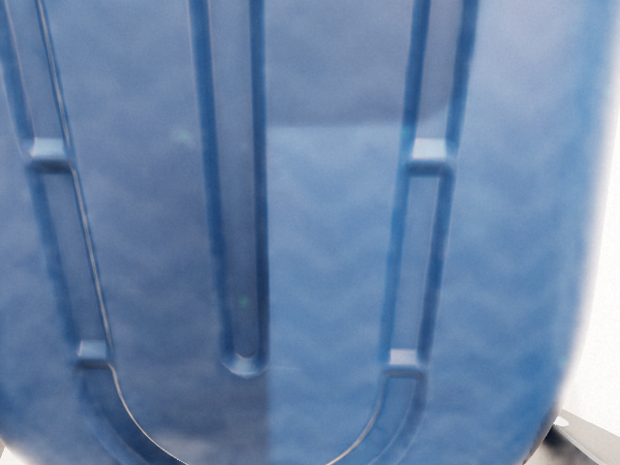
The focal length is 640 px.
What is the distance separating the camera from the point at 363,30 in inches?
2.76

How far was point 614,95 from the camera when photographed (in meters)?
0.075

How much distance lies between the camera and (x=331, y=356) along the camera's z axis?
84mm

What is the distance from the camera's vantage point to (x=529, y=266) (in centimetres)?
7.8

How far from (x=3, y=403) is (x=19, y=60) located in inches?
1.88

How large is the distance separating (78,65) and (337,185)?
3.3 centimetres

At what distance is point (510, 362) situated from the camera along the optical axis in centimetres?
8.3

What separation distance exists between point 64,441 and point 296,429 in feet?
0.111

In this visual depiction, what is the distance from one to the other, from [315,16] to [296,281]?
3.2 centimetres

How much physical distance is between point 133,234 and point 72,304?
0.015m

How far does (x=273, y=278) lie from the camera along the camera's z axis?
0.081 meters

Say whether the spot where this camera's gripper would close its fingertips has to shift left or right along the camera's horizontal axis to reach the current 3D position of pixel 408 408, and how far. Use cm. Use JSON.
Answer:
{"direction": "right", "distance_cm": 2.1}

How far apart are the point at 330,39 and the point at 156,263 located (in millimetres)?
35

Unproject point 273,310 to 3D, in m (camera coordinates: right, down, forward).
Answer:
(-0.005, 0.010, 0.082)

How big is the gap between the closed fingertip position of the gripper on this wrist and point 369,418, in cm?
2.7

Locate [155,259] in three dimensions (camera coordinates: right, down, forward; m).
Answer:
(-0.019, 0.003, 0.081)

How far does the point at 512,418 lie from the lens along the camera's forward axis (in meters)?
0.086

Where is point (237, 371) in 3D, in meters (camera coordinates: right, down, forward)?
(-0.010, 0.019, 0.086)

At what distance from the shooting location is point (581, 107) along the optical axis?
0.237ft

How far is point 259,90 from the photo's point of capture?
74 millimetres

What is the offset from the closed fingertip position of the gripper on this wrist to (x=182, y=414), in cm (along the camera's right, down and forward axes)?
(-1.0, -0.7, -1.9)
